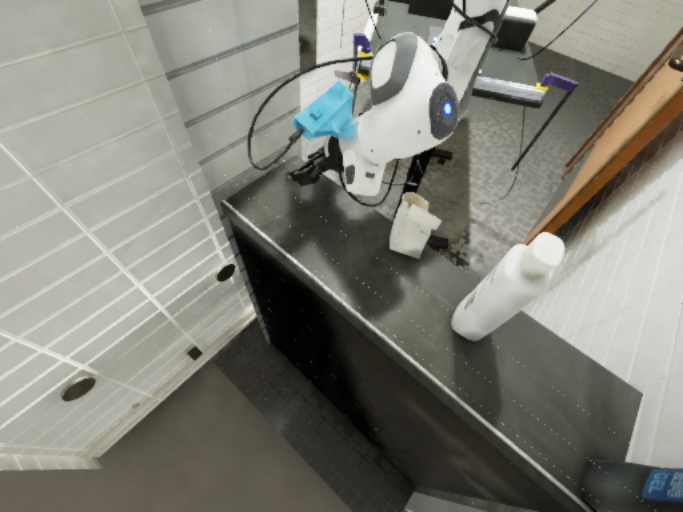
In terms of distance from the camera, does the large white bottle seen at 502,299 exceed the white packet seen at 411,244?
no
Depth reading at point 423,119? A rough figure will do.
41 centimeters
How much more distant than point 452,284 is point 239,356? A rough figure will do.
78 centimeters
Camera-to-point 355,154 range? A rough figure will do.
51 centimeters
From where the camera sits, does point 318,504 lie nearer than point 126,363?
no
